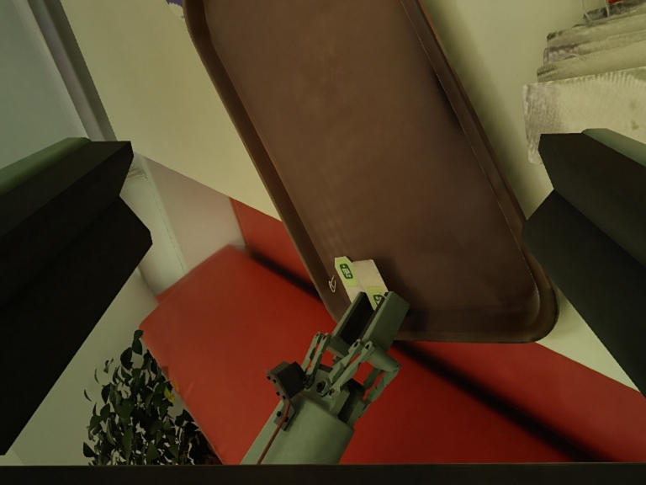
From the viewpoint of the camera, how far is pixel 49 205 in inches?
2.36

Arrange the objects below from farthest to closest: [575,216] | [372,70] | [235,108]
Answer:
1. [235,108]
2. [372,70]
3. [575,216]

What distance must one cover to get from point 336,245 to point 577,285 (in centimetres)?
42.4

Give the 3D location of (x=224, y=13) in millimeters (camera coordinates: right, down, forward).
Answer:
(-101, -235, 478)

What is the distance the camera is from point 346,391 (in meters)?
0.366

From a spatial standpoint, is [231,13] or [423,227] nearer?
[423,227]

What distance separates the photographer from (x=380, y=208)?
40.4 cm

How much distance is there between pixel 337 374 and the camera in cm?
38.1

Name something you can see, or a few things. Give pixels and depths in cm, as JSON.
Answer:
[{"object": "white tea bag", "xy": [365, 274], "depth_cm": 43.2}]

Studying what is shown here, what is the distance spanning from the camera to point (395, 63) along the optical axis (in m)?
0.318

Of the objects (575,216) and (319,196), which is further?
(319,196)

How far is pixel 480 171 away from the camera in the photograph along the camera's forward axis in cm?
29.9

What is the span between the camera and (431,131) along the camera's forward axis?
0.319 m

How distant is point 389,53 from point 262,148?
238 mm

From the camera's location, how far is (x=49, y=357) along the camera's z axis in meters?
0.060

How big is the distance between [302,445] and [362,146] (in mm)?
239

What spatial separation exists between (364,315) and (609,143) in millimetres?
385

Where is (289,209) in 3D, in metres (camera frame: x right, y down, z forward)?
(-0.038, -0.038, 0.530)
